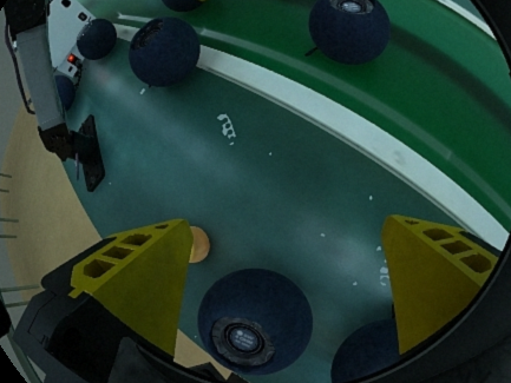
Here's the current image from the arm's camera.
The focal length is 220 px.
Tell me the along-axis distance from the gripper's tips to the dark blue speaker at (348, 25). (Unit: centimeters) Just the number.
23.0
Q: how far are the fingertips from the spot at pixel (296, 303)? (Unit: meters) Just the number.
0.136
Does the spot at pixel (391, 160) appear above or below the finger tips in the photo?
above
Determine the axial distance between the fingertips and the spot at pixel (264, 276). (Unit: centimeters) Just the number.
5.3
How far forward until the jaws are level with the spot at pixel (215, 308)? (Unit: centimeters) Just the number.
1.2
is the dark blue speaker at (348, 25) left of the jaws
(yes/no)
no
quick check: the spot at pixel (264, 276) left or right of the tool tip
left
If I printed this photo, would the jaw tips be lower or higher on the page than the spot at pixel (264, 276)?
higher
